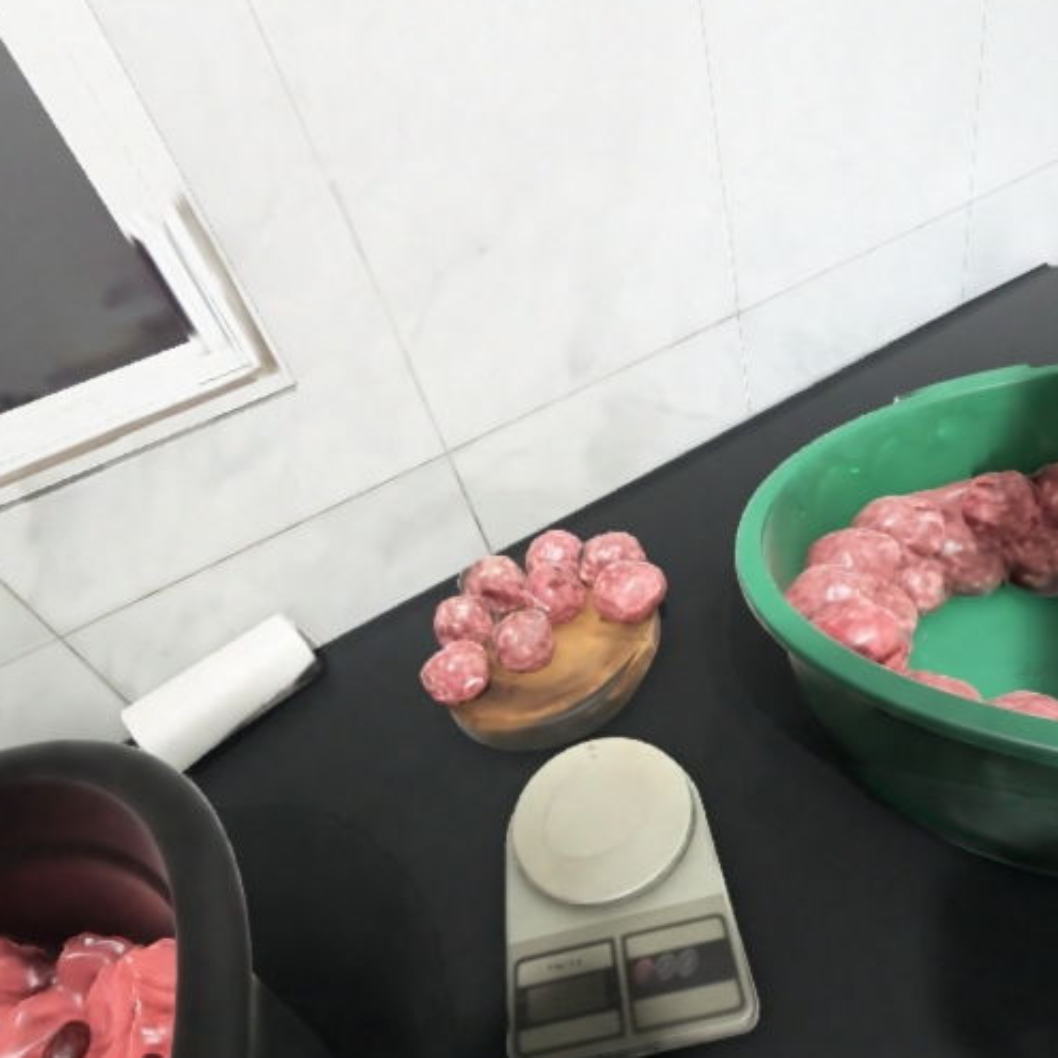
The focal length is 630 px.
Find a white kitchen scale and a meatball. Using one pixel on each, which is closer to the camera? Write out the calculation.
White kitchen scale: at (642, 973), depth ≈ 39.3 cm
Meatball: at (456, 674), depth ≈ 58.3 cm
Compare the depths: 39.3 < 58.3
Answer: white kitchen scale
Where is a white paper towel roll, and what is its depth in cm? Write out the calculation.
Pixel: (210, 687)
Opposite edges: (201, 662), (243, 726)
Size in pixels = √((243 − 201)² + (726 − 662)²) = 77 px
Physical size ≈ 8.6 cm
Distance = focal length × physical size ÷ size in pixels = 630 × 8.6 ÷ 77 = 70.4 cm
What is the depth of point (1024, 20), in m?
0.908
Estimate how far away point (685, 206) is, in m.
0.795
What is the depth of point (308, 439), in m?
0.711
